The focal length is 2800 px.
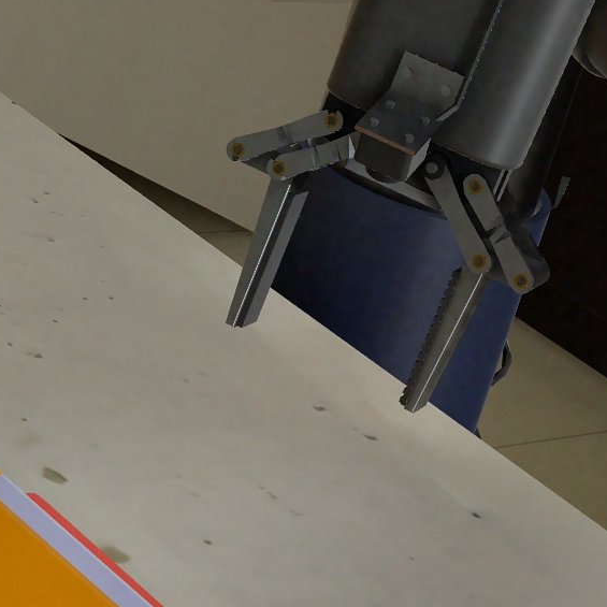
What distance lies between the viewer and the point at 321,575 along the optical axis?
1441mm

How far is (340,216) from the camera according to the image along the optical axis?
182.4cm

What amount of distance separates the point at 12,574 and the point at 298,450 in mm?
306

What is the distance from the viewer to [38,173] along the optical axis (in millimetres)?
1843

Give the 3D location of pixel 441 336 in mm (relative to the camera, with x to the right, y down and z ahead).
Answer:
(57, 14, 1169)

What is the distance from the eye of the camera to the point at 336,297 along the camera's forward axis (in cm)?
183.7

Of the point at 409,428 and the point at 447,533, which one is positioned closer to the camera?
the point at 447,533

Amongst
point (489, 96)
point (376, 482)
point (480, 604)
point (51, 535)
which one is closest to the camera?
point (489, 96)

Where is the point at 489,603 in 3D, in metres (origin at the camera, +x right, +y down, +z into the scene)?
(0.097, 0.157, 1.464)

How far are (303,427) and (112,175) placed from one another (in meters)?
0.345

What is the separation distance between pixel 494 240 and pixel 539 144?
2.239ft

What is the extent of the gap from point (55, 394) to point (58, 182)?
0.321 metres

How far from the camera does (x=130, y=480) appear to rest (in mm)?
1478

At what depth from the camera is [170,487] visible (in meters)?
1.484

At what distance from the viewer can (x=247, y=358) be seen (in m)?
1.665

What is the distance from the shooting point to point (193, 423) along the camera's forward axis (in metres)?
1.562

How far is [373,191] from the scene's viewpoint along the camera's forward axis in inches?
71.60

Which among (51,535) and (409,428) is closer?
(51,535)

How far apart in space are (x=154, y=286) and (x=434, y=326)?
0.575 m

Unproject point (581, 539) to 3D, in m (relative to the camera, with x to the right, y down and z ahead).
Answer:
(0.156, 0.132, 1.565)

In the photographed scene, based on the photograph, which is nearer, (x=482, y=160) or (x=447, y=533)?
(x=482, y=160)

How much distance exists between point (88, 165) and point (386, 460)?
0.394m

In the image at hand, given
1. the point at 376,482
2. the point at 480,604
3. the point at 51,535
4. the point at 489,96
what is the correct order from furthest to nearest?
the point at 376,482 > the point at 480,604 > the point at 51,535 > the point at 489,96
